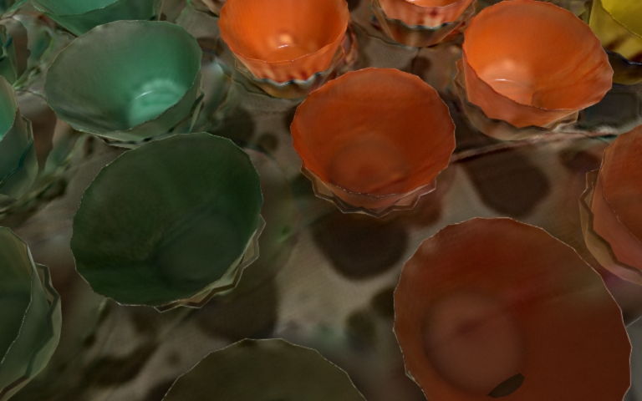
The picture puts the orange baking cup at (x=545, y=58) at a depth of 12.0 cm.
The camera's distance to the spot at (x=330, y=5) comes out to 12.6 cm.
From the lens, the spot at (x=563, y=98) is about 11.5 cm away.
distance from the spot at (x=165, y=182) to the orange baking cup at (x=545, y=58) is roughly 12.1 cm
Comparing the green baking cup at (x=136, y=73) and the spot at (x=165, y=182), the smaller distance from the camera belongs to the spot at (x=165, y=182).
The camera is separated from the spot at (x=383, y=2) by 13.1 cm.
In the real scene, the spot at (x=94, y=153) and the green baking cup at (x=136, y=73) are separated by 3.0 cm, point to point.
Of the spot at (x=94, y=153) and the spot at (x=442, y=346), the more distant from the viewpoint is the spot at (x=94, y=153).
